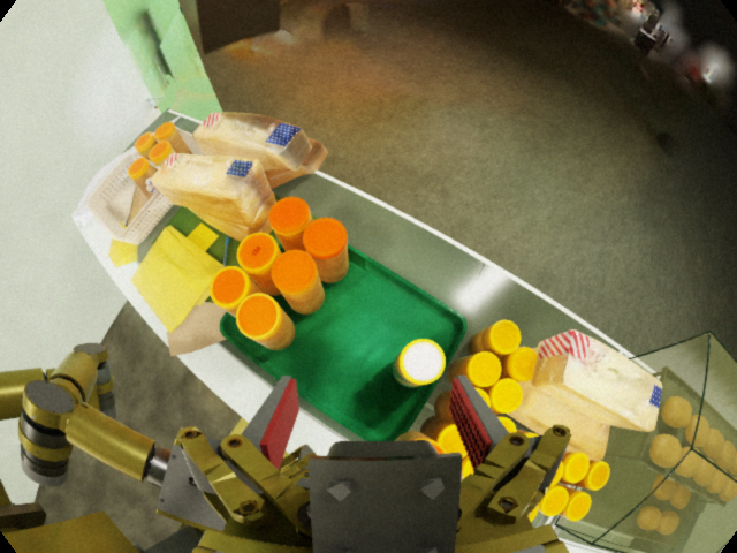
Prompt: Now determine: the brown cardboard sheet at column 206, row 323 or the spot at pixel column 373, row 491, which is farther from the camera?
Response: The brown cardboard sheet at column 206, row 323 lies farther out.

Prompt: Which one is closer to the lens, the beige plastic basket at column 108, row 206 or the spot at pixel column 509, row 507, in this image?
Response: The spot at pixel column 509, row 507 is nearer.

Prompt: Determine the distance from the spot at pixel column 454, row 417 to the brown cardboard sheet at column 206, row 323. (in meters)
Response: About 0.591 m.

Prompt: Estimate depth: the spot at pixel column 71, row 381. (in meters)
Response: I'd say 0.253 m.

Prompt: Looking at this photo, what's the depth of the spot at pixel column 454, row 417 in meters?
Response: 0.147 m, roughly.

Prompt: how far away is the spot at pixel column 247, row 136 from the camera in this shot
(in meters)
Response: Somewhere near 0.534 m.

